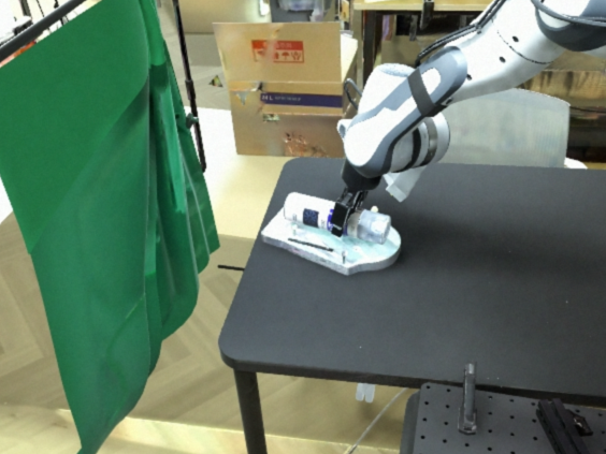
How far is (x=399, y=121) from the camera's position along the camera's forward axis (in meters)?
0.874

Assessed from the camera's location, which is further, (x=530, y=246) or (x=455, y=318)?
(x=530, y=246)

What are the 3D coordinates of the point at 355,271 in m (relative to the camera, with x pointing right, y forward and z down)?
(0.100, 1.168, 0.084)

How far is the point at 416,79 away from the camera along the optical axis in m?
0.841

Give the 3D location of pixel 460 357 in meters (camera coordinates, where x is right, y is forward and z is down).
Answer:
(0.255, 0.987, 0.212)

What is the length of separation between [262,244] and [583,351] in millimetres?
624

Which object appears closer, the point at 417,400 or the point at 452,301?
the point at 417,400

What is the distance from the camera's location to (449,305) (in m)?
1.087

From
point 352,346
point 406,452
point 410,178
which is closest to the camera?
point 406,452

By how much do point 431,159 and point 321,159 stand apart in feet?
1.886

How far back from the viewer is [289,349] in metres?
1.018

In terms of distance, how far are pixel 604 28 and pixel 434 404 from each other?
551mm

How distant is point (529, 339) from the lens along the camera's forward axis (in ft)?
3.323

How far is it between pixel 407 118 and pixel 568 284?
0.497 m

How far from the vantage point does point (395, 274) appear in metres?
1.163

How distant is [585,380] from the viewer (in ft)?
3.082

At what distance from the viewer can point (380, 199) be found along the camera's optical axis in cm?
137.6
